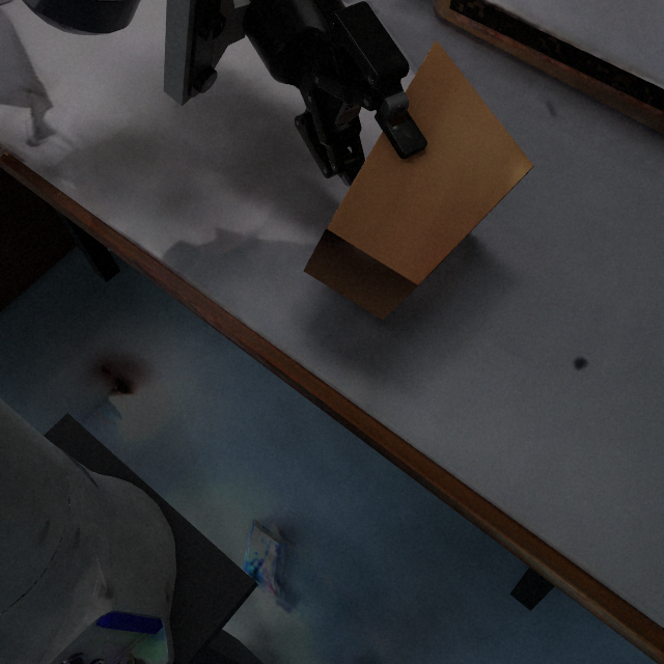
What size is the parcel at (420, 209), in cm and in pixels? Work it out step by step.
Actual span: about 17.1 cm
Opposite edges: (362, 306), (485, 102)
Span in pixels = sqrt((485 - 362)^2 + (306 - 102)^2) = 238 px
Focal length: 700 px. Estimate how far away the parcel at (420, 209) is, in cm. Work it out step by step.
Depth = focal length * actual span / span in pixels = 700 * 17.1 / 238 = 50.3 cm
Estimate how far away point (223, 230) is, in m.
0.631
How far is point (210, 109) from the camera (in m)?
0.714
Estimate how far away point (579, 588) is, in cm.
45.5
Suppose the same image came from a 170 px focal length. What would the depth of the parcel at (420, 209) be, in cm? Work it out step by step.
Depth = focal length * actual span / span in pixels = 170 * 17.1 / 238 = 12.2 cm
